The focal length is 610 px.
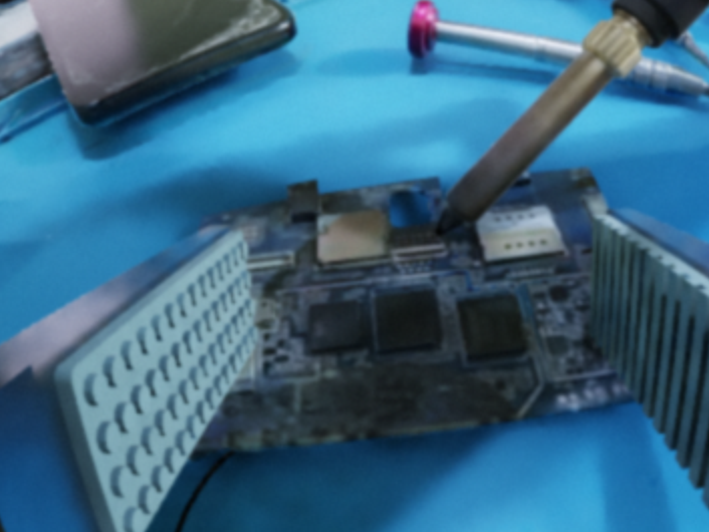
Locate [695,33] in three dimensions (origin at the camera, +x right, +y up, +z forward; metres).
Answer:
(0.122, 0.085, 0.187)

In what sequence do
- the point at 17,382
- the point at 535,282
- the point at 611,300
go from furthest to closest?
the point at 535,282 > the point at 611,300 > the point at 17,382

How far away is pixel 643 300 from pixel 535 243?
4.7 cm

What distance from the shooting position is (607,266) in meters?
0.093

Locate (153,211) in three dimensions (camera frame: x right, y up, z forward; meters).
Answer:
(-0.051, 0.014, 0.150)

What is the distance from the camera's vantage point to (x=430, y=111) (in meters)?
0.165

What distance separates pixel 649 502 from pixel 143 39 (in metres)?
0.183

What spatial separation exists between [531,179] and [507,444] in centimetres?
6.5

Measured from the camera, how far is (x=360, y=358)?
11.1 centimetres

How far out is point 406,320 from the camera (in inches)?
4.49

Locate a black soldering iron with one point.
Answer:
[657,17]

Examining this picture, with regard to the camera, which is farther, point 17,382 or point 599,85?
point 599,85

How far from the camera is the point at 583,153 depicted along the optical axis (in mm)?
147

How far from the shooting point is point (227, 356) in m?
0.096

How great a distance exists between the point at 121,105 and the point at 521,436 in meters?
0.134

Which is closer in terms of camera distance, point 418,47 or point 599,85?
point 599,85

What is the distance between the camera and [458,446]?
0.330 feet

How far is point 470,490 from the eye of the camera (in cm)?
9.5
